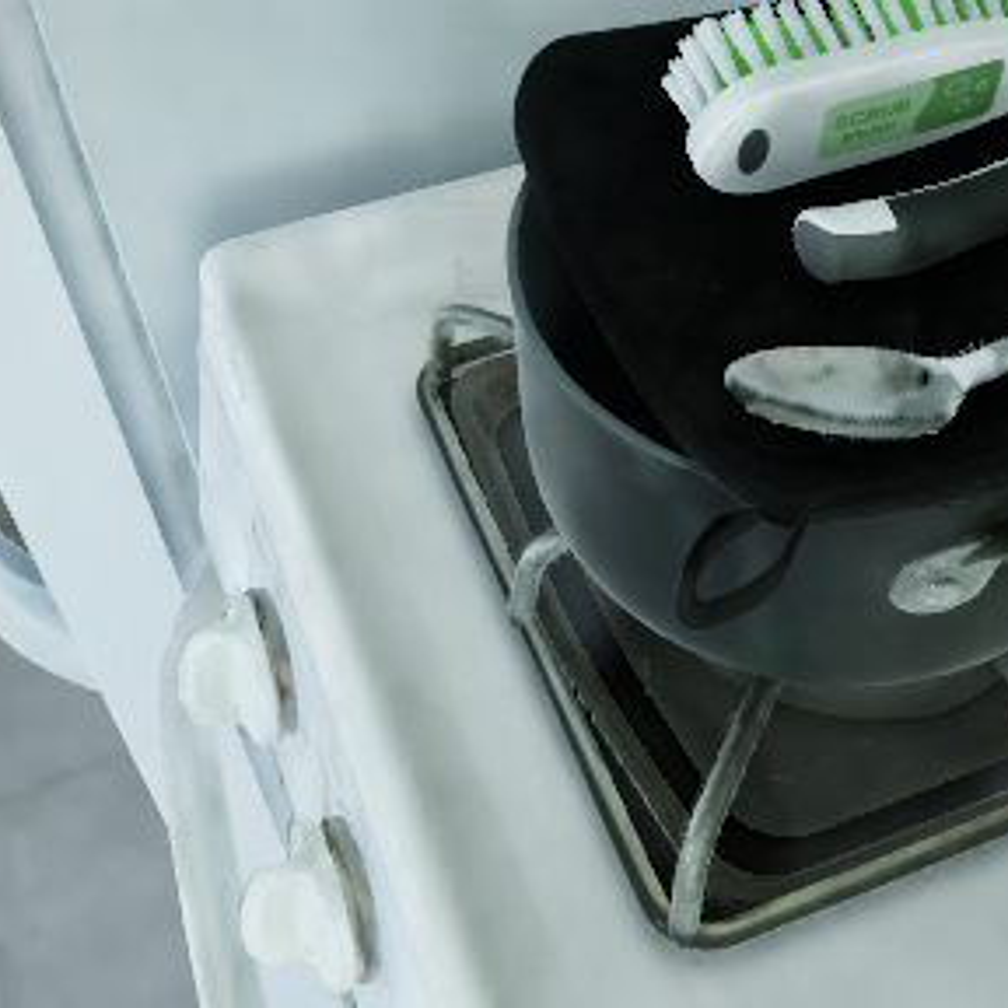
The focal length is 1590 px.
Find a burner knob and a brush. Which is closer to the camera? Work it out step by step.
Burner knob: pixel (243, 666), depth ≈ 49.5 cm
Brush: pixel (946, 78), depth ≈ 37.4 cm
Comparison: 37.4 < 49.5
Closer to the camera: brush
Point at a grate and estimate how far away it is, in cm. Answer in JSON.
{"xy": [701, 824], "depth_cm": 37.0}
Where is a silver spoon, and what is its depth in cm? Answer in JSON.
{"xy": [771, 390], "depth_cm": 32.9}
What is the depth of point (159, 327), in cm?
58.8
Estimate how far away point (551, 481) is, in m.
0.381
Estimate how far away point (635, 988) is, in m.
0.384
